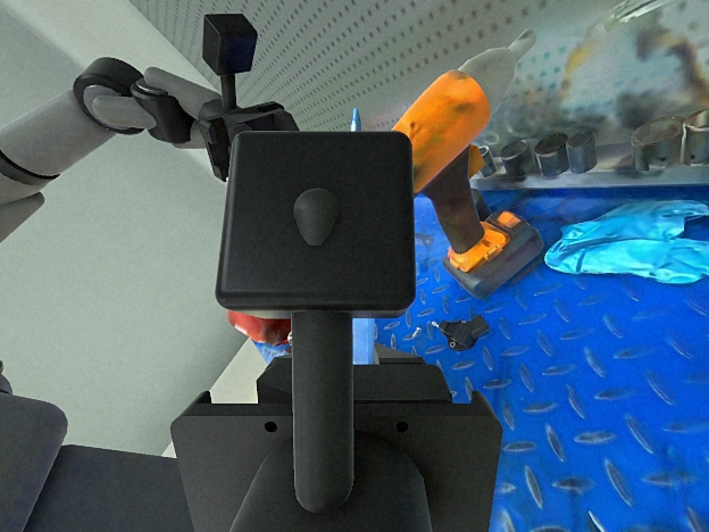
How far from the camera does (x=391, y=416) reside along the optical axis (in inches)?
3.16

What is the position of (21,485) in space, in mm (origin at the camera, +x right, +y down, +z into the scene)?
(-226, 152, 201)

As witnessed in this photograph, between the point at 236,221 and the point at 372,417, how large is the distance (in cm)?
6.5

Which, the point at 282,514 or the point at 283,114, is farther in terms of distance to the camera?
the point at 283,114

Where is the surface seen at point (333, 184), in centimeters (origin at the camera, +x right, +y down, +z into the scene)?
(-0.4, -1.7, 6.3)

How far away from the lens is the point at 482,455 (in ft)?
0.26

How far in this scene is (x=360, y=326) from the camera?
17.1 centimetres

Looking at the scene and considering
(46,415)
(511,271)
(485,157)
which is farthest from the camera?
(485,157)

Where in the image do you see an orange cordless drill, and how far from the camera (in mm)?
(448, 108), 230 mm

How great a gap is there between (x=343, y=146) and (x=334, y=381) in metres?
0.05

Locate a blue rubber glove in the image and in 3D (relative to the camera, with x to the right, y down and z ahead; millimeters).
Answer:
(628, 229), at (288, -37, 274)

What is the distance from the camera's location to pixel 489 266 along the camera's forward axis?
0.32m

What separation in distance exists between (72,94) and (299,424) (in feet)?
1.60

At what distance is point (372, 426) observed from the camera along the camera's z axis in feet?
0.27

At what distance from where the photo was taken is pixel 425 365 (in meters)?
0.10

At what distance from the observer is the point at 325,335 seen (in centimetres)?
5.8

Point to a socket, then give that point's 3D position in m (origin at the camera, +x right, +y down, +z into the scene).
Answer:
[656,148], at (0.295, -0.113, 0.260)

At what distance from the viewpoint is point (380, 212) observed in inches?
2.35

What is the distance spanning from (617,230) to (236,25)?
16.60 inches

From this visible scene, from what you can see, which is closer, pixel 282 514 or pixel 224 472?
pixel 282 514
